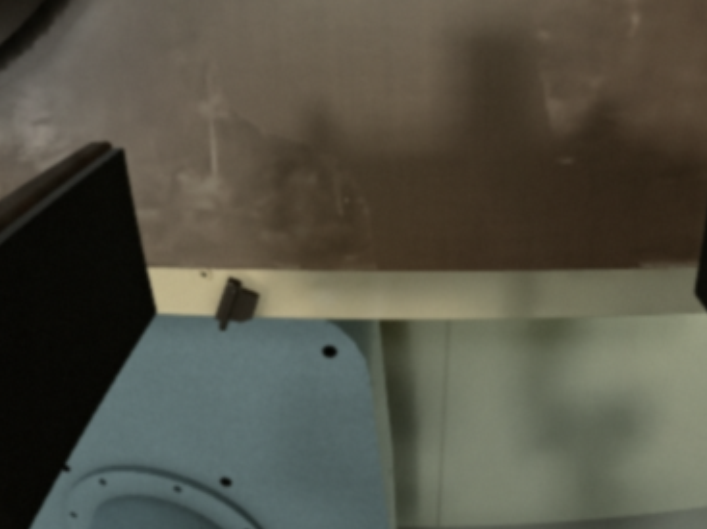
Can you estimate how far the point at 594,220 is from the point at 361,302? (in cm)
=> roughly 9.6 cm
Can you estimate how far the point at 224,6 is from the point at 442,8? (in cm)
=> roughly 7.5 cm
Can you estimate how far the point at 212,453 is from the point at 605,451? (in cm)
=> roughly 72.1 cm
Is the point at 442,8 nearer the camera than the point at 361,302 is? True or false?
=> true
